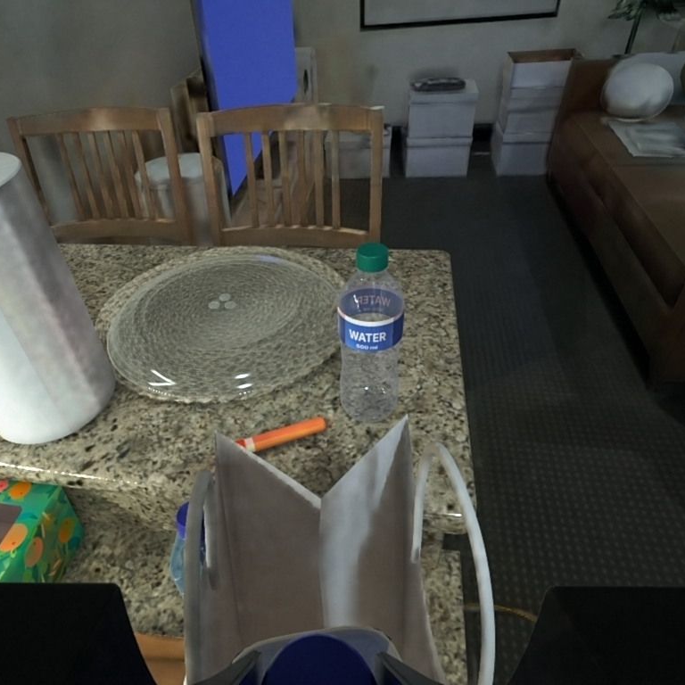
Which is more near to the fingers, the white paper bag at 301,548 or the clear water bottle at 358,325? the white paper bag
